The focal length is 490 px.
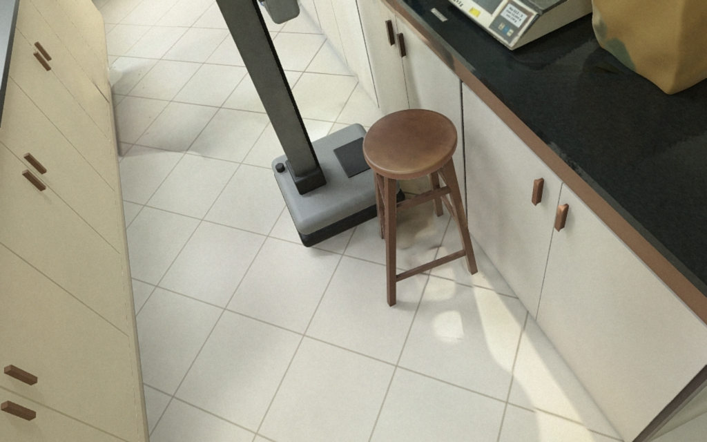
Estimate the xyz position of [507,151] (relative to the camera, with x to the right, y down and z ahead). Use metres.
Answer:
(0.430, -0.194, 1.362)

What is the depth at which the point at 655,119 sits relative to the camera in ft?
3.526

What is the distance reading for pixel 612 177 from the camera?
3.303 ft

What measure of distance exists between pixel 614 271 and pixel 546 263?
33.6 cm

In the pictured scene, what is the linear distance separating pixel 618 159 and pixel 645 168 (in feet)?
0.178

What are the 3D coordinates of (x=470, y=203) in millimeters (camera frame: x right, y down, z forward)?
(446, -67, 1856)

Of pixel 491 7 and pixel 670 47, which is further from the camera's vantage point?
pixel 491 7

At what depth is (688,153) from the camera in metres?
1.004

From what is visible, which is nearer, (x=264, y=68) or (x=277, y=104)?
(x=264, y=68)

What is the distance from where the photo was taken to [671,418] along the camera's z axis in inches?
47.95

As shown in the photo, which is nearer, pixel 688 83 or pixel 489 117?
pixel 688 83

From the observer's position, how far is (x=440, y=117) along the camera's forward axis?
4.963 feet

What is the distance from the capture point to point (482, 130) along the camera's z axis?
145.9 cm

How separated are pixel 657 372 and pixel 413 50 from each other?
4.015ft

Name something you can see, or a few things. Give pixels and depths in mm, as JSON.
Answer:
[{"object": "cream cabinet door", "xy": [508, 177], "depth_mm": 1427}, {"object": "brown wooden stool", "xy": [399, 158], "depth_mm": 1439}]

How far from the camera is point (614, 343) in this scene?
1.256 m

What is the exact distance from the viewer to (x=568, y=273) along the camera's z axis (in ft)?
4.363

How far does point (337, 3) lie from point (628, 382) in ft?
6.871
